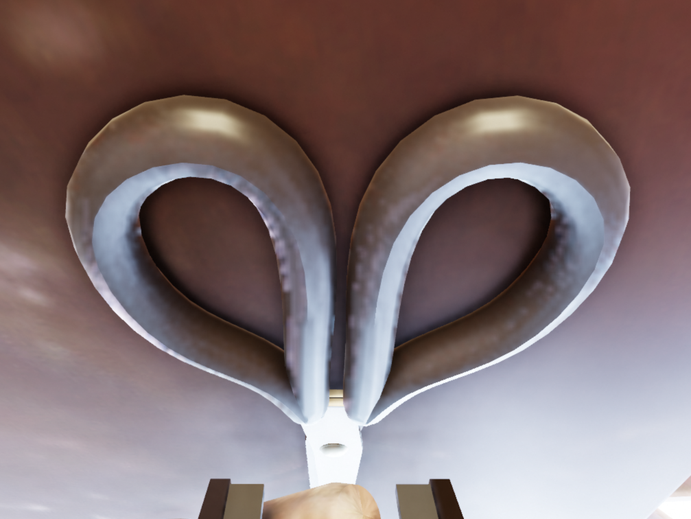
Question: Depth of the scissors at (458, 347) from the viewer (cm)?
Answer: approximately 8.3 cm

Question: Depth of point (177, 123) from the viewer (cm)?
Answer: approximately 5.0 cm

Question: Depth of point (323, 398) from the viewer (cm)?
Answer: approximately 9.3 cm

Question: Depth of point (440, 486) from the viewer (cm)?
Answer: approximately 10.4 cm

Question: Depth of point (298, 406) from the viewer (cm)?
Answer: approximately 9.3 cm

